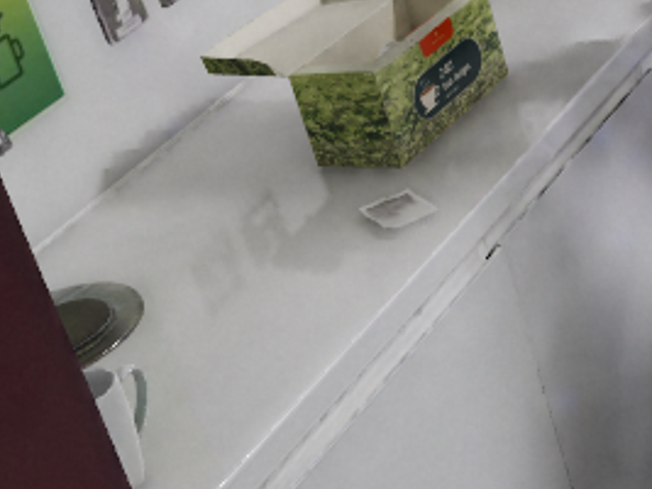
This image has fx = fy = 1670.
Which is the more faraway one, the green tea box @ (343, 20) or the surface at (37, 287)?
The green tea box @ (343, 20)
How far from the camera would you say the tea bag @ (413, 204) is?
1.84 m
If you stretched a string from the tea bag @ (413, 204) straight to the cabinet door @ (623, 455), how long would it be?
0.48 m
